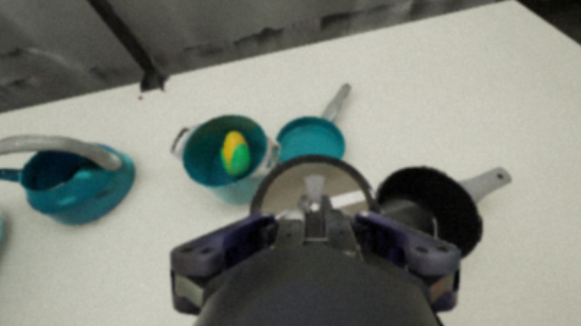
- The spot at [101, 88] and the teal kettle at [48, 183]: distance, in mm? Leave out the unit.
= 418
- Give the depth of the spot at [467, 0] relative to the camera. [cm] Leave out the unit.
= 84.4
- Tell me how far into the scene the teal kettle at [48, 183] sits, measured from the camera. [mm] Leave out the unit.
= 402
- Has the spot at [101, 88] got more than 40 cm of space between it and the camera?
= Yes
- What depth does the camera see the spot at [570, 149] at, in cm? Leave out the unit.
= 35.2
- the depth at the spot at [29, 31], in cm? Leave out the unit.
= 54.6
